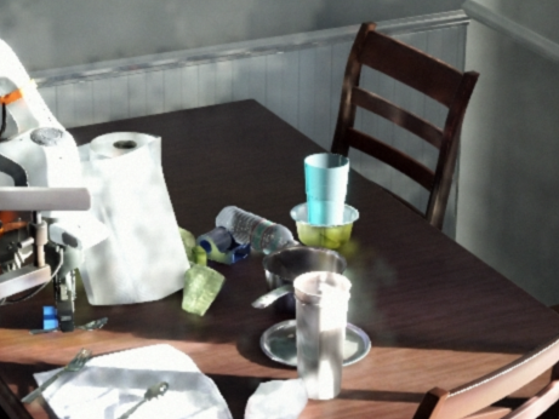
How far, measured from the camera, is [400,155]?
4468 mm

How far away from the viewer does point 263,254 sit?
151.56 inches

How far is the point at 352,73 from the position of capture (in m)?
4.568

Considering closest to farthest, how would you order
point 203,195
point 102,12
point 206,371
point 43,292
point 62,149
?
1. point 62,149
2. point 206,371
3. point 43,292
4. point 203,195
5. point 102,12

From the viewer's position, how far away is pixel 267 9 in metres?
4.600

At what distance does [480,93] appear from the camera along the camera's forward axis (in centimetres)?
486.3

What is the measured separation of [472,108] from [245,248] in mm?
1244

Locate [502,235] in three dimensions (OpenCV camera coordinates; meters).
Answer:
(0.545, 0.064, 4.880)

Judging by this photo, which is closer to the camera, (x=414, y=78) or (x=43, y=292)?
(x=43, y=292)

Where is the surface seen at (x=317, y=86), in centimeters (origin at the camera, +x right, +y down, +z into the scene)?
(8.9, -29.2, 472.9)

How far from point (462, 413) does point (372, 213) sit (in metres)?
1.050

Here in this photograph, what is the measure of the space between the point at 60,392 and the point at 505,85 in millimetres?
1799

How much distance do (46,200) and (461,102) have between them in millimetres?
1585

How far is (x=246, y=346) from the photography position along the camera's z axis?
11.467 feet

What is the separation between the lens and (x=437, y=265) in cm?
381.6

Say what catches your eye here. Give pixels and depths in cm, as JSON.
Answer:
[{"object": "large white cloth", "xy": [132, 369], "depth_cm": 340.6}, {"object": "spoon", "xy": [152, 395], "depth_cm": 331.6}, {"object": "chair", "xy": [480, 389], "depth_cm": 302.0}, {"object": "tall tumbler", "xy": [325, 371], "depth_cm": 329.8}]

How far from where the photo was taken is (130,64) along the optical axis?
4.476 meters
